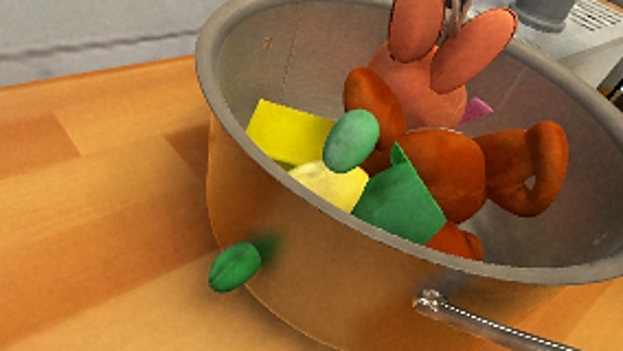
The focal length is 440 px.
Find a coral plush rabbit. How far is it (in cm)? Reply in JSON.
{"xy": [431, 102], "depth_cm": 13.4}
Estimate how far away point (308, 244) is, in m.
0.09
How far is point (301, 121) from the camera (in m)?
0.15
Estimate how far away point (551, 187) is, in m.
0.11
